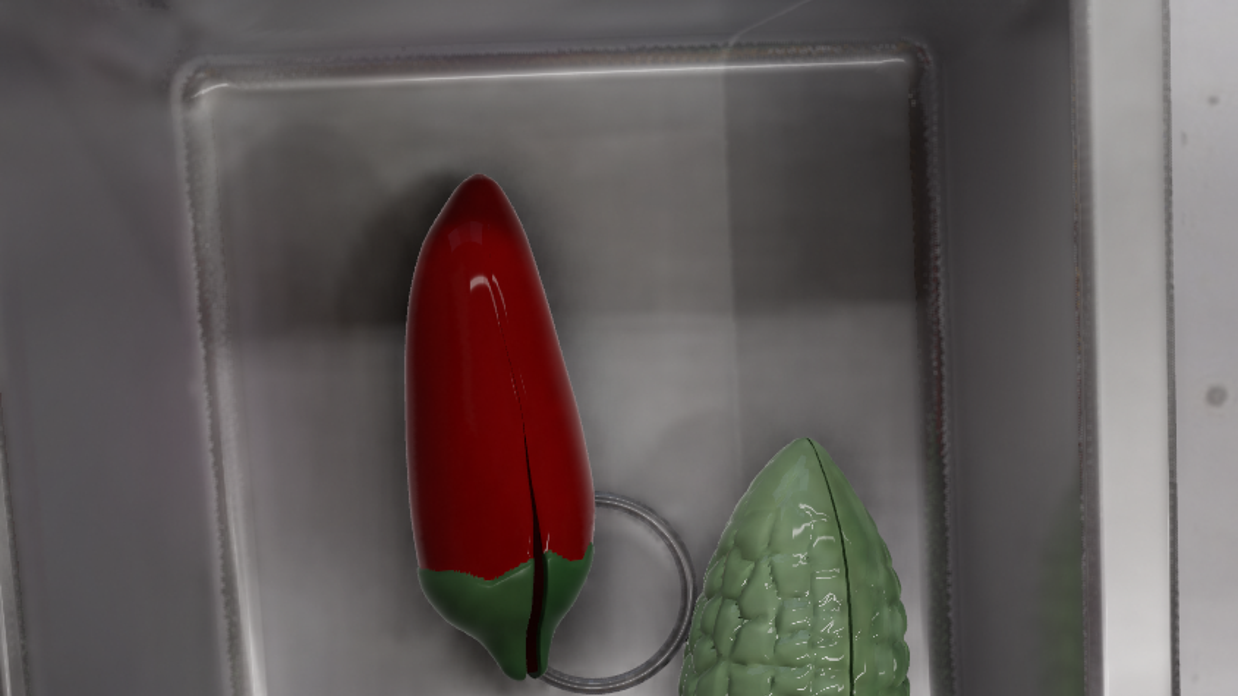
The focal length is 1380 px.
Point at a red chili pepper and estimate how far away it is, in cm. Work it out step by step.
Pixel: (493, 389)
Edge pixels: (469, 177), (520, 681)
Span in the image = √((520 − 469)² + (681 − 177)²) = 507 px
Physical span ≈ 8.9 cm
Distance = focal length × physical span ÷ span in the image = 1380 × 8.9 ÷ 507 = 24.2 cm
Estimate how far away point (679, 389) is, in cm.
26.5
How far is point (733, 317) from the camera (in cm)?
26.4
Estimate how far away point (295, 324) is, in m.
0.260
